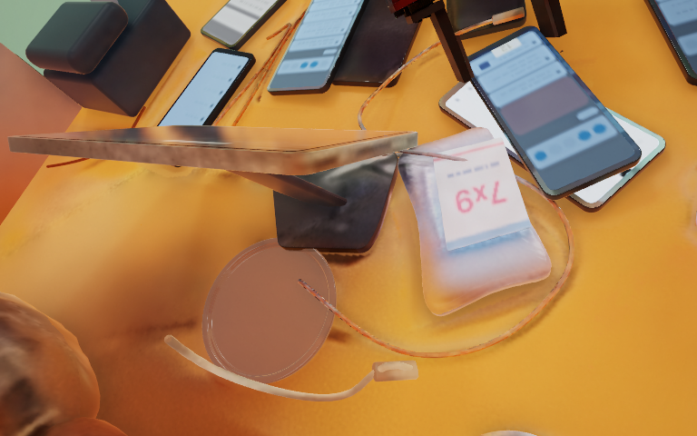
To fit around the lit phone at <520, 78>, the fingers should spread seven centimetres.
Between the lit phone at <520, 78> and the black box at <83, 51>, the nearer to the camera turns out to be the lit phone.
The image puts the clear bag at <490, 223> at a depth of thirty-four centimetres.
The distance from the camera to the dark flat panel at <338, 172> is forty-three centimetres.
